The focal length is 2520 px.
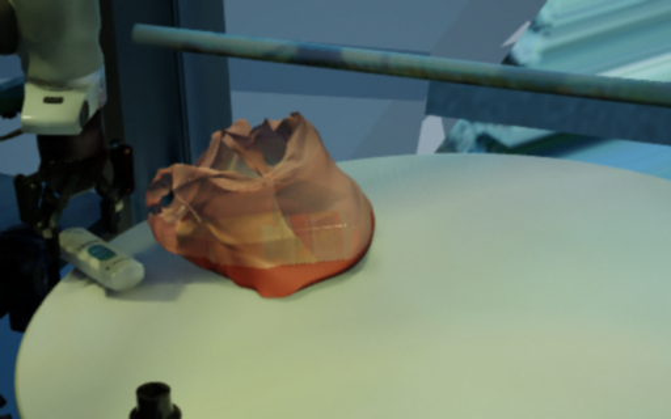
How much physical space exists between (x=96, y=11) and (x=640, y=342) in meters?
0.673

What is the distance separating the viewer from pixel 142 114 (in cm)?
385.1

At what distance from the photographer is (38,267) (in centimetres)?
296.5

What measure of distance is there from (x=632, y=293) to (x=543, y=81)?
87.4 cm

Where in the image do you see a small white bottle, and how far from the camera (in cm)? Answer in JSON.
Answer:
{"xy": [112, 270], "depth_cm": 275.2}

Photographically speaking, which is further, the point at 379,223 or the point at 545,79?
the point at 545,79

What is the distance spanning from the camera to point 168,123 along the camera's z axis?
3943 millimetres

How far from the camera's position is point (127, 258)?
277.3 cm

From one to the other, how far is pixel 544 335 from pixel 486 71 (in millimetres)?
991

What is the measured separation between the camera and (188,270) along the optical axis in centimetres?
280.2

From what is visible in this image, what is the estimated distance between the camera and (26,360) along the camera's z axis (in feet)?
8.650

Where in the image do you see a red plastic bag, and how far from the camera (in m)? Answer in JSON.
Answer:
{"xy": [233, 210], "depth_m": 2.713}

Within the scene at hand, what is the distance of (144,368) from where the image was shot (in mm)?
2613

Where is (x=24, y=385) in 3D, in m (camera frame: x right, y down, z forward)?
(-0.320, 0.181, 2.591)

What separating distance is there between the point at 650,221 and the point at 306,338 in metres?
0.458

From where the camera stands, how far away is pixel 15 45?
8.828 ft

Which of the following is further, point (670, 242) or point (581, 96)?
point (581, 96)

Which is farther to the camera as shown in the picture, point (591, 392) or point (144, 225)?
point (144, 225)

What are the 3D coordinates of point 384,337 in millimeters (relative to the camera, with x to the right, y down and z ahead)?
(52, 134, 2654)
